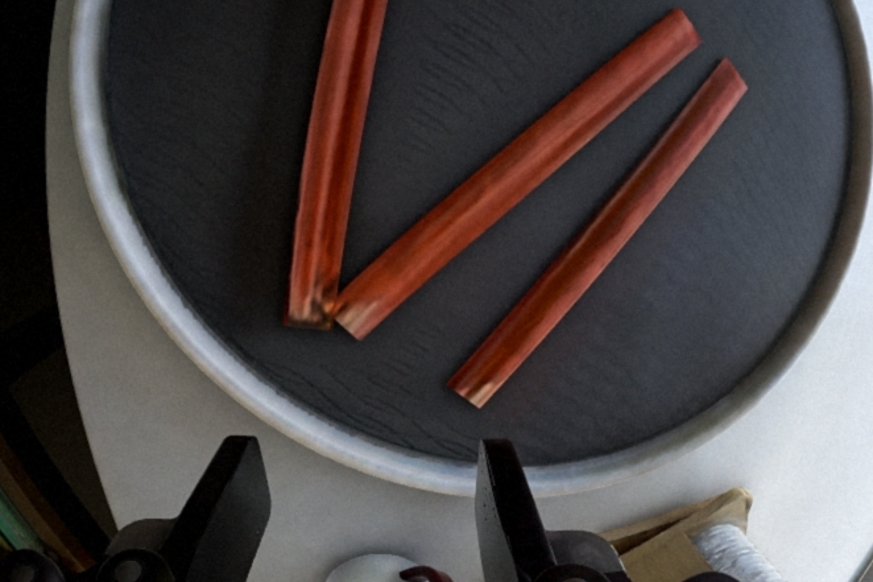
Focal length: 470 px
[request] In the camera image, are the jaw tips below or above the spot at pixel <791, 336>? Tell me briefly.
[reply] The jaw tips appear below the spot at pixel <791, 336> in the camera image.
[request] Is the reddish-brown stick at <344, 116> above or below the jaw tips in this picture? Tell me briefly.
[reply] In the picture, the reddish-brown stick at <344, 116> is above the jaw tips.
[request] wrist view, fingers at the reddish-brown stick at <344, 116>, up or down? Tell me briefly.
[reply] Looks like up.
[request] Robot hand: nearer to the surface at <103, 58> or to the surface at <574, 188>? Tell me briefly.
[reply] It's the surface at <574, 188>.
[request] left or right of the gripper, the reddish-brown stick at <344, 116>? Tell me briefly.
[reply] I'd say left.
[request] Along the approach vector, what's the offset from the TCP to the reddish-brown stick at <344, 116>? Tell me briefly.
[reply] Estimated 0.100 m.
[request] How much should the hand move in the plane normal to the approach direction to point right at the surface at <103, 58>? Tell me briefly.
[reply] It's 0.124 m to the left and 0.124 m up.
